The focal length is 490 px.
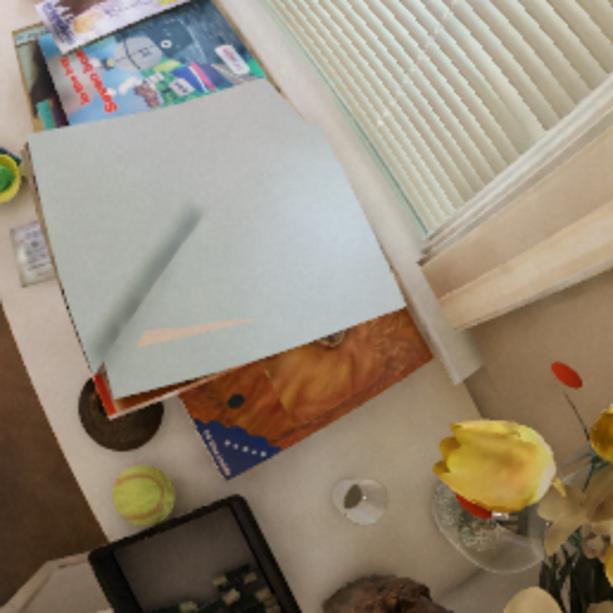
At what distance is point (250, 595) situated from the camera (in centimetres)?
48.0

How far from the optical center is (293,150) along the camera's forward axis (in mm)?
483

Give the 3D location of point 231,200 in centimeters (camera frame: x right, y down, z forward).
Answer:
(-6.9, -9.8, 44.5)

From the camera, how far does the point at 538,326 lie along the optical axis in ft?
1.480

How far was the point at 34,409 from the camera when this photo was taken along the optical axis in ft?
4.609

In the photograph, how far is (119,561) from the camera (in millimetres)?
462

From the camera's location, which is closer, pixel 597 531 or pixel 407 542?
pixel 597 531

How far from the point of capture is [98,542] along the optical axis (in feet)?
4.473

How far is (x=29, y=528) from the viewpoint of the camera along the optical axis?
1.305m

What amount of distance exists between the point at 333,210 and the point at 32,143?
299mm

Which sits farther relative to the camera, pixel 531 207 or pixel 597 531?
pixel 531 207

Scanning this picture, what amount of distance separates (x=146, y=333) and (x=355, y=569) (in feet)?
1.216

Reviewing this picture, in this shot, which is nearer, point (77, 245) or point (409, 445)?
point (77, 245)

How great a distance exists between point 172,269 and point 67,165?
13.8cm

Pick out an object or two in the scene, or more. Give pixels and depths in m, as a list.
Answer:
- brown wood stump (378, 611): 0.422 m
- pale blue-grey sheet (274, 255): 0.447 m
- black tray (188, 552): 0.483 m
- tennis ball (146, 497): 0.432 m

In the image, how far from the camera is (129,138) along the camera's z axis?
1.399 ft

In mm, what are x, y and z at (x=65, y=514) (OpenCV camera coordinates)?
(-741, 688, 1354)

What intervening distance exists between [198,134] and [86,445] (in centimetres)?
35.1
